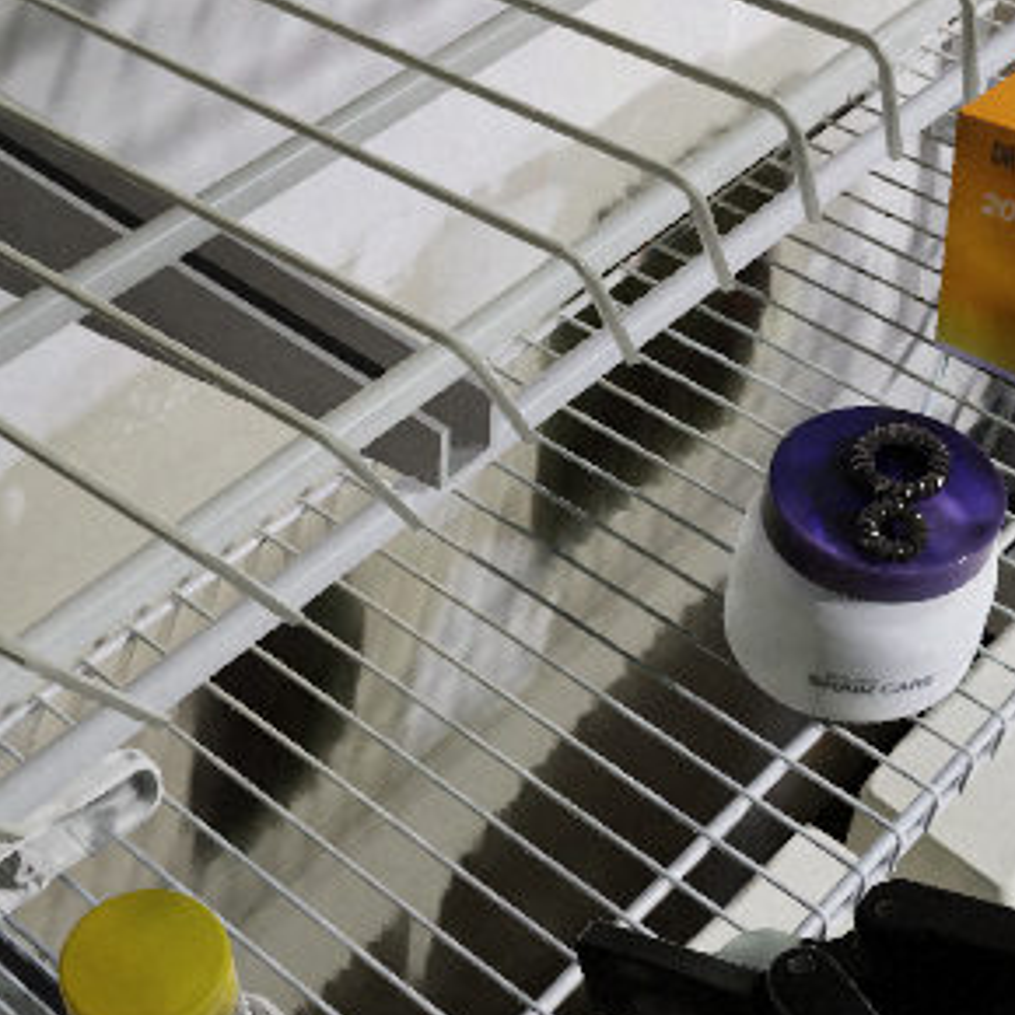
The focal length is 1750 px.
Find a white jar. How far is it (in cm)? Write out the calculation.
Pixel: (890, 663)
Edge pixels: (724, 592), (975, 644)
Span in the image = √((975 − 724)² + (644 − 592)²) = 256 px
Physical span ≈ 9.8 cm
Distance = focal length × physical span ÷ span in the image = 1750 × 9.8 ÷ 256 = 67.0 cm
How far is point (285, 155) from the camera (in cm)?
27.3
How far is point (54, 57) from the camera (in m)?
0.578
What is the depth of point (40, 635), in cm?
21.1
